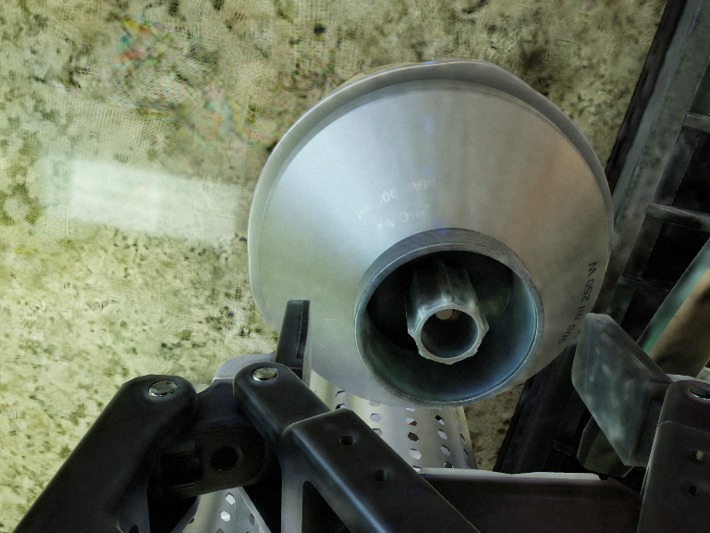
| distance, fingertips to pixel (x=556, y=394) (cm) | 22.5 |
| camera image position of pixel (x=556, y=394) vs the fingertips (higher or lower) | lower |
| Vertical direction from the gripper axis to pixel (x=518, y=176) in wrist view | up |
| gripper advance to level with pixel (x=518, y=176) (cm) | 2.7 |
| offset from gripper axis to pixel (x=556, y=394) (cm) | right by 10.0, down by 12.4 |
